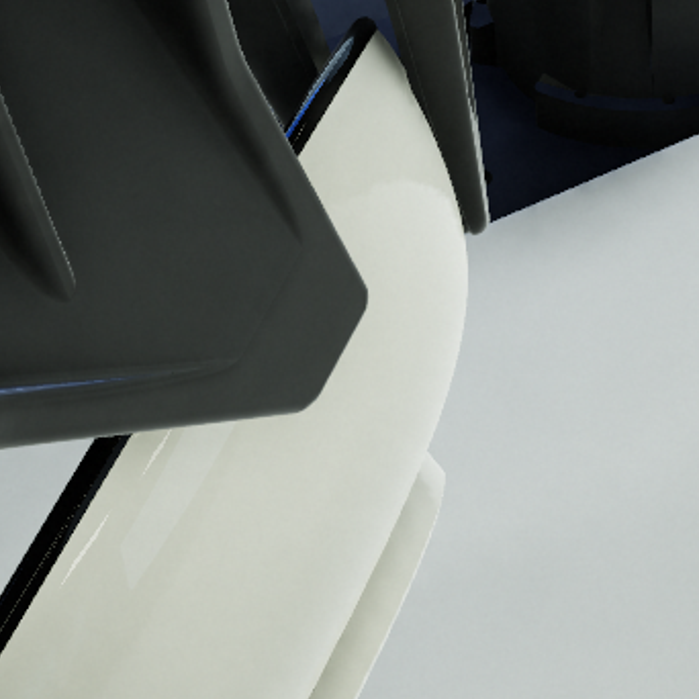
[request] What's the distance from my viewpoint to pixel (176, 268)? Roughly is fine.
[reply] Approximately 22 cm
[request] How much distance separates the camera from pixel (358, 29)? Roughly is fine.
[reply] Approximately 31 cm
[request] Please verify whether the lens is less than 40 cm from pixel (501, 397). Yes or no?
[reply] No
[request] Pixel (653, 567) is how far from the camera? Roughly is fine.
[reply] Approximately 45 cm
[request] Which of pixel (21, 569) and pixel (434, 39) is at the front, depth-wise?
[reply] Pixel (21, 569)
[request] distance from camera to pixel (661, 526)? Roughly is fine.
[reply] Approximately 46 cm
